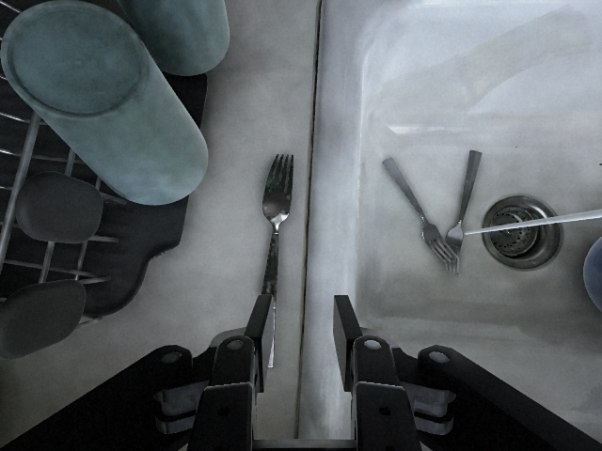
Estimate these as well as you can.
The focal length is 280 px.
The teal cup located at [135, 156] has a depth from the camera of 15.8 cm.
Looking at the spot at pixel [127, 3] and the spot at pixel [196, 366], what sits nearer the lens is the spot at pixel [196, 366].
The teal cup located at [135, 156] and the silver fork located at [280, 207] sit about 12.1 cm from each other.
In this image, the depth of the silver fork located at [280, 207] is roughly 25.0 cm.
